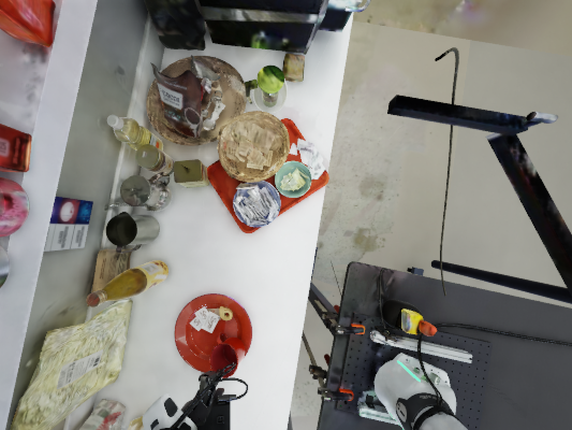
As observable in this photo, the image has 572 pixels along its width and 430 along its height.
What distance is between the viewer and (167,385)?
0.658m

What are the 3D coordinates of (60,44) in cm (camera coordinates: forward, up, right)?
(22.1, 20.7, -27.5)

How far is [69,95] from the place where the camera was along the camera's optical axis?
23.9cm

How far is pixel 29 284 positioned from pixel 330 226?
157.8 centimetres

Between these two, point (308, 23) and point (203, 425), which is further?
point (308, 23)

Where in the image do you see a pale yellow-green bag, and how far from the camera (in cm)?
[68, 382], 48.0 cm

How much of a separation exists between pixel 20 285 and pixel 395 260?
6.245 ft

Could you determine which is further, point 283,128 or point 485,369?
point 485,369

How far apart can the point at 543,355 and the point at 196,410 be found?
1089 millimetres

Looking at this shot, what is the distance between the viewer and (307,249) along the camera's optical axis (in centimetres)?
72.9

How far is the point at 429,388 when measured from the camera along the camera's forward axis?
23.17 inches

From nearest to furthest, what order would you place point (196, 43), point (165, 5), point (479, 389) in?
1. point (165, 5)
2. point (196, 43)
3. point (479, 389)

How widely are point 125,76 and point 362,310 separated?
103.3cm

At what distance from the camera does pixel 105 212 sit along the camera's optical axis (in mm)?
565

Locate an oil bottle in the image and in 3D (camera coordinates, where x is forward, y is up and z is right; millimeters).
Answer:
(125,132), at (512, 223, -440)

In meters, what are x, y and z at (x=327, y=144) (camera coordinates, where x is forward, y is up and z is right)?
(0.752, 0.250, 0.138)

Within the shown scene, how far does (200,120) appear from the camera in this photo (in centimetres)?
63.0

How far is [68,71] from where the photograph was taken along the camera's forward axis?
9.20 inches

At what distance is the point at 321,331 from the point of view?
162.5 centimetres
